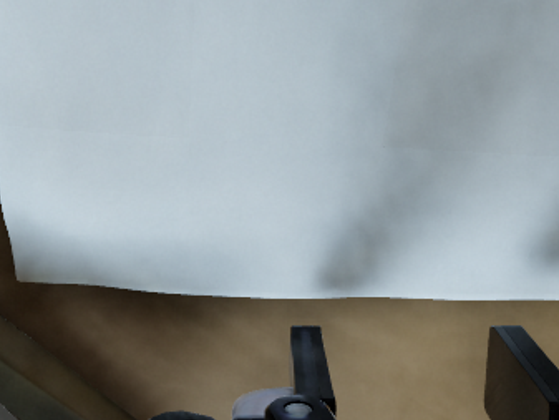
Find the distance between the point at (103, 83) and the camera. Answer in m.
Around 0.140 m.
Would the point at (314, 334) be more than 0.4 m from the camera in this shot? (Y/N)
N.
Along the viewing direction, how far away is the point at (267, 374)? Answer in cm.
Around 19.1 cm.
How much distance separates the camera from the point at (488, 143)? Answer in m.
Around 0.156 m.
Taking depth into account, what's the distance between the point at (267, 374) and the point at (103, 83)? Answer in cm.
Around 9.0 cm.
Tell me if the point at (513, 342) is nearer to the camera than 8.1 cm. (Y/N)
N.
